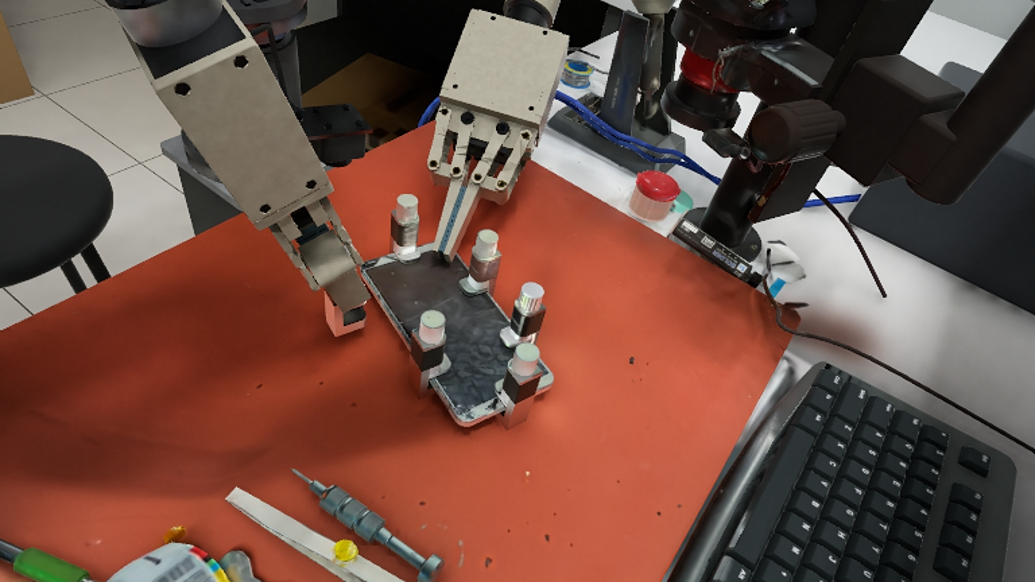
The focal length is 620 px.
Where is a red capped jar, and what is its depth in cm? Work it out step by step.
Location: (640, 204)
Opposite edges: (629, 199), (667, 214)
Size in the image = √((667 − 629)² + (214 − 199)²) = 41 px
Physical size ≈ 3.9 cm
Distance = focal length × physical size ÷ size in the image = 620 × 3.9 ÷ 41 = 59.0 cm
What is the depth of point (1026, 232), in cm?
56.8
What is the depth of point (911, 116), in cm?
36.2
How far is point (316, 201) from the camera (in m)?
0.295
